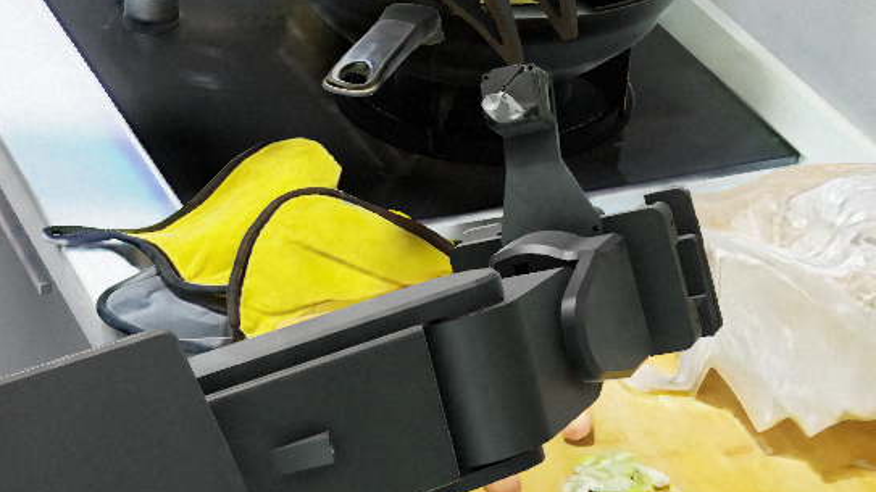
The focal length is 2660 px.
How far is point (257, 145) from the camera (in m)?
1.798
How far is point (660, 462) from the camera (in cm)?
153.3
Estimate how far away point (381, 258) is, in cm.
167.6
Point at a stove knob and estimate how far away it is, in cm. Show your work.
Position in the image: (160, 13)
Edge pixels: (124, 3), (178, 3)
Apparent size = 178 − 124 = 54 px
Physical size ≈ 4.1 cm
Distance = focal length × physical size ÷ apparent size = 2660 × 4.1 ÷ 54 = 202.0 cm
